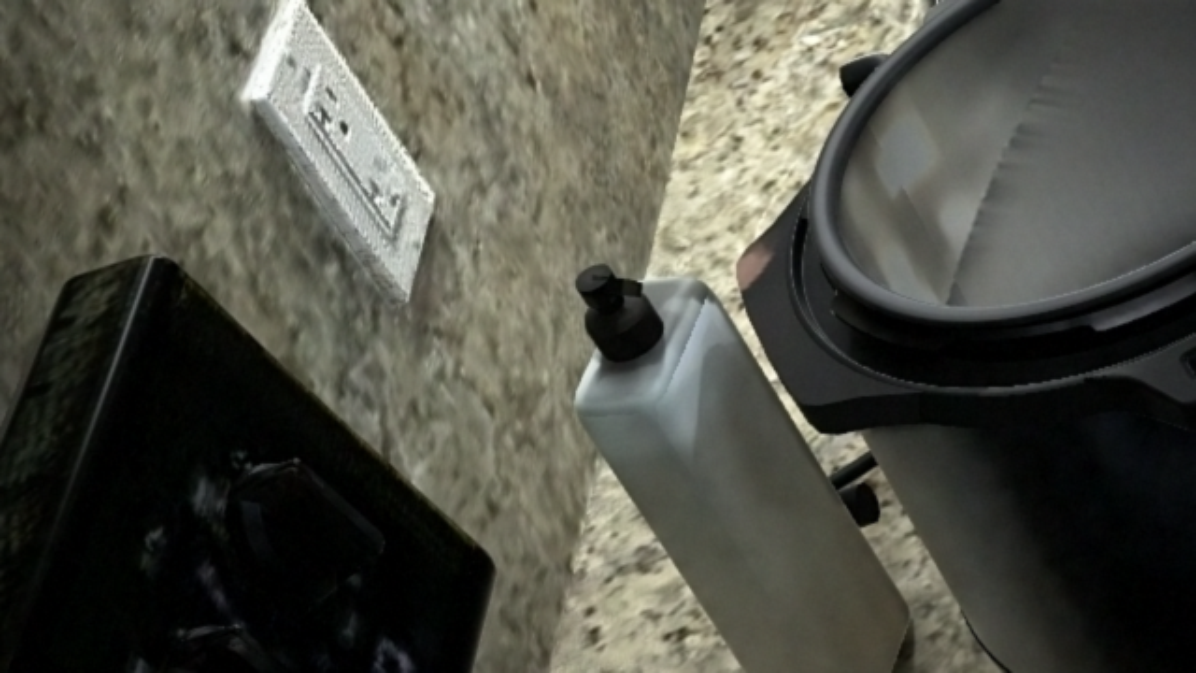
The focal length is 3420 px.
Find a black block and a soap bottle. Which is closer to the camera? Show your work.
Black block: at (279, 511), depth ~ 99.3 cm
Soap bottle: at (772, 546), depth ~ 120.2 cm
Compare the depths: 99.3 < 120.2
Answer: black block
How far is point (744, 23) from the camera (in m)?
1.663
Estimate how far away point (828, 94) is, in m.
1.580
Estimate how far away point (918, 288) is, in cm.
116.9
